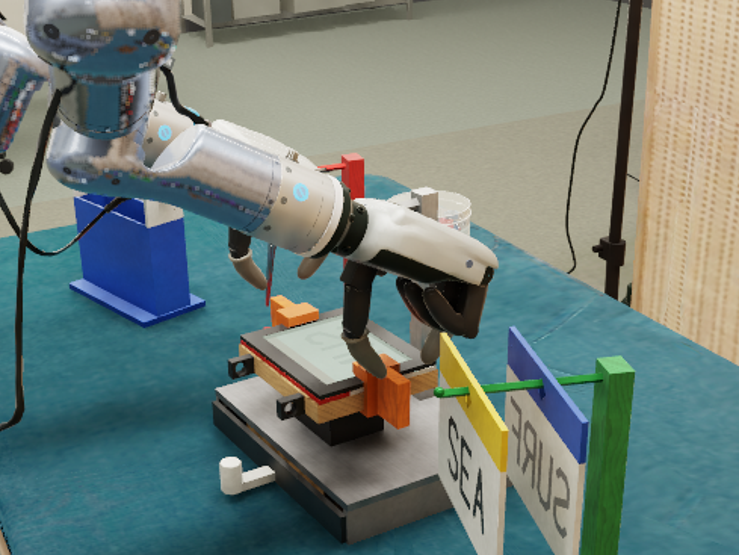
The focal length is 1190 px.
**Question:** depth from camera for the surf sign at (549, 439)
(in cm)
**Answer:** 73.7 cm

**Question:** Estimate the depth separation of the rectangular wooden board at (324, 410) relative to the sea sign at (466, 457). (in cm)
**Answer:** 15.8 cm

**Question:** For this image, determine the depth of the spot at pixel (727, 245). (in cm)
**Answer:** 207.4 cm

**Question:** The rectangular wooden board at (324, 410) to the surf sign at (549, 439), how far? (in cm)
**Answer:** 22.5 cm

